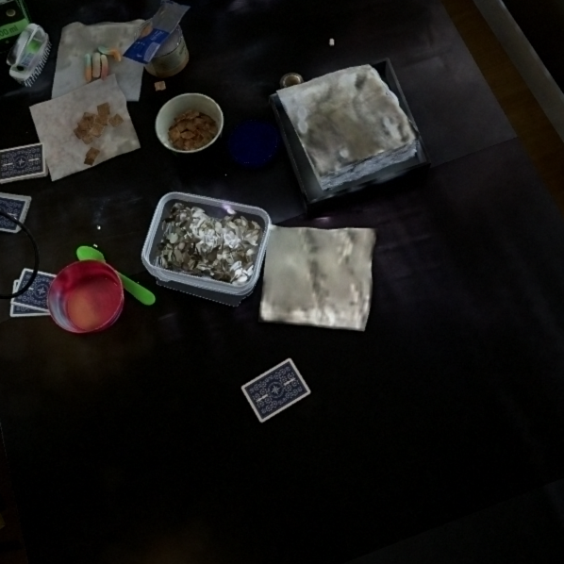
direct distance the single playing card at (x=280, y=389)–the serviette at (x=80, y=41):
30 inches
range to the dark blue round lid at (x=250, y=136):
44 inches
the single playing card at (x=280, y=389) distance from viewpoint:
38 inches
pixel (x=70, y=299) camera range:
41 inches
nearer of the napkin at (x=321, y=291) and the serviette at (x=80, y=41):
The napkin
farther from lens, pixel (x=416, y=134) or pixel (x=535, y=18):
Pixel (x=535, y=18)
